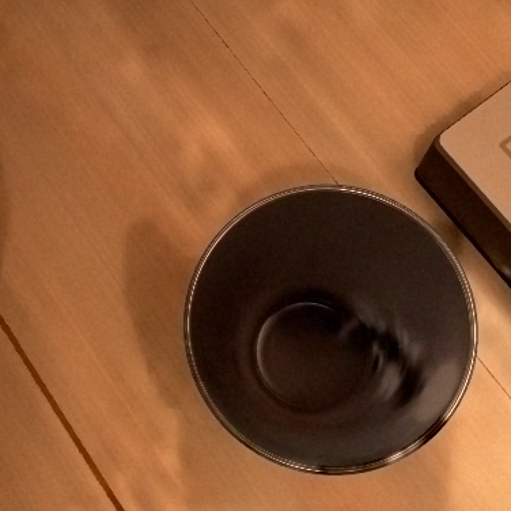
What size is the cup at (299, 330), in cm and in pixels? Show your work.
Actual span ≈ 7.5 cm
Edges: (183, 330), (478, 330)
Span in pixels = 478 − 183 = 295 px
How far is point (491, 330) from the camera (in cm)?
27.7
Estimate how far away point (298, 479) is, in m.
0.269
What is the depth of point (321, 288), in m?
0.268
